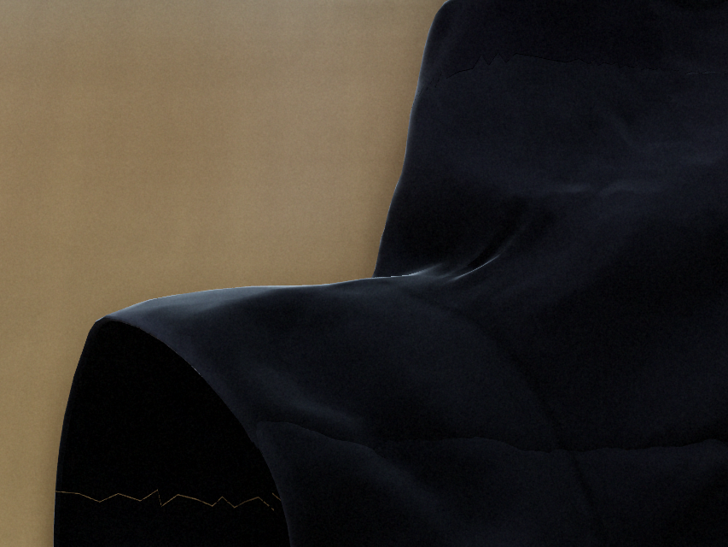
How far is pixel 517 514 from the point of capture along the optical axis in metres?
0.206

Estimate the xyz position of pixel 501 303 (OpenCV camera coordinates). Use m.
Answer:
(0.029, 0.006, 0.220)

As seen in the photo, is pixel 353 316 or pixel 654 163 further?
pixel 654 163

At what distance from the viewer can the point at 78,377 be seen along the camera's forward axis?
0.222 metres

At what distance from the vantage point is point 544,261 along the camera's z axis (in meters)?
0.220

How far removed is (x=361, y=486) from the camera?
196mm

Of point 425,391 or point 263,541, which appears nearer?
point 425,391

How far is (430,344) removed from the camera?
0.211 m

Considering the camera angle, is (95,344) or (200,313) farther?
(95,344)

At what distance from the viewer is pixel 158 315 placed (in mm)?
202

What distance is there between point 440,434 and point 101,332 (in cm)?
7.4

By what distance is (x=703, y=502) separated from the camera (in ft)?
0.708

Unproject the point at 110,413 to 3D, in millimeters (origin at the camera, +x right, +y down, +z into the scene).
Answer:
(-56, 31, 232)

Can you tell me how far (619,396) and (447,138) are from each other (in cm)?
7.0

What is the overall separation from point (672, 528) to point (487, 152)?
0.089 m

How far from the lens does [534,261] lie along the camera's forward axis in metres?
0.222

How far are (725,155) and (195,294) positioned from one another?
12.0 centimetres

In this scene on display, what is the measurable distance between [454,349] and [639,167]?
0.199 ft

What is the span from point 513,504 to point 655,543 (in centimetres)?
3.4

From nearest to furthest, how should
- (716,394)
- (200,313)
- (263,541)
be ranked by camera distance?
1. (200,313)
2. (716,394)
3. (263,541)

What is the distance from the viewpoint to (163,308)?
0.204m

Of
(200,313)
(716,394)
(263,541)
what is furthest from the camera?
(263,541)

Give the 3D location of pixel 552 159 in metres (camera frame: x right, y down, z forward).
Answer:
(0.042, -0.025, 0.232)
